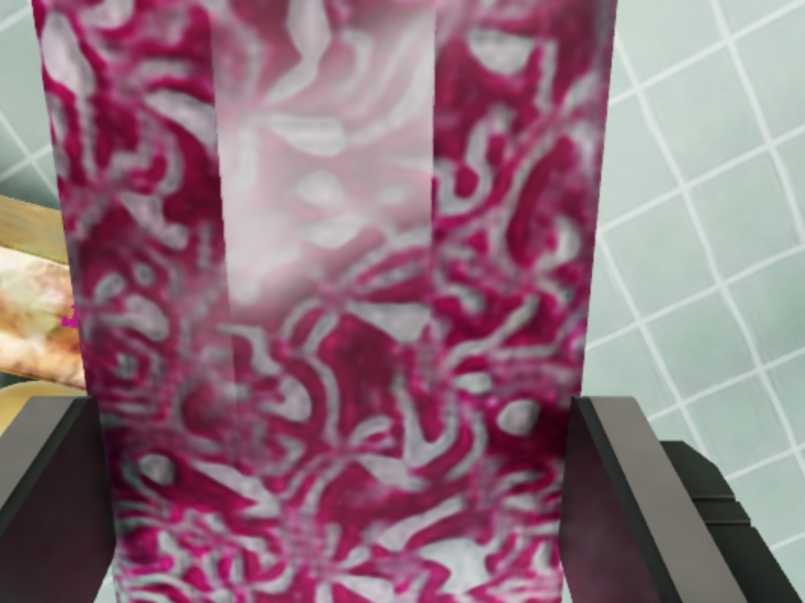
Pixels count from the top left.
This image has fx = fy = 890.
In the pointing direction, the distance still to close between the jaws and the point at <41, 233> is 228 mm.
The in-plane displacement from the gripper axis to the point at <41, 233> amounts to 121 mm left and 44 mm down.
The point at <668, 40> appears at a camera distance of 348 mm.
